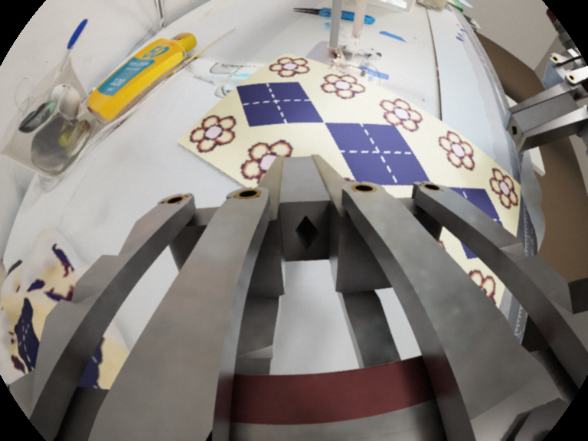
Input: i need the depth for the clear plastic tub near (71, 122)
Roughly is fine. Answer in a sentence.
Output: The estimated depth of the clear plastic tub near (71, 122) from the camera is 12 centimeters.
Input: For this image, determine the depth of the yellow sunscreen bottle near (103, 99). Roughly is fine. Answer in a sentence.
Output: From where the picture was taken, the yellow sunscreen bottle near (103, 99) is about 14 centimeters away.
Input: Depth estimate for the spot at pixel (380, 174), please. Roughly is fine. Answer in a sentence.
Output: The camera sees the spot at pixel (380, 174) at a depth of 13 centimeters.
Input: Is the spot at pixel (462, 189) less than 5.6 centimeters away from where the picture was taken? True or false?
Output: false
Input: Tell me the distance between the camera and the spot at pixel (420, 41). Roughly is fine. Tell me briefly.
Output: The spot at pixel (420, 41) sits 20 centimeters from the camera.
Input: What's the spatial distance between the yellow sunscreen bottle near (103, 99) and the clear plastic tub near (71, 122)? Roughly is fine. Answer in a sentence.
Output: The actual distance between the yellow sunscreen bottle near (103, 99) and the clear plastic tub near (71, 122) is close to 4 centimeters.
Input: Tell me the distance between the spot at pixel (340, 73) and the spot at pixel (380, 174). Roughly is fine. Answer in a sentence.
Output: Going straight from the spot at pixel (340, 73) to the spot at pixel (380, 174) covers 10 centimeters.
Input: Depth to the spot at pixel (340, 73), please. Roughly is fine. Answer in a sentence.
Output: The camera is separated from the spot at pixel (340, 73) by 16 centimeters.
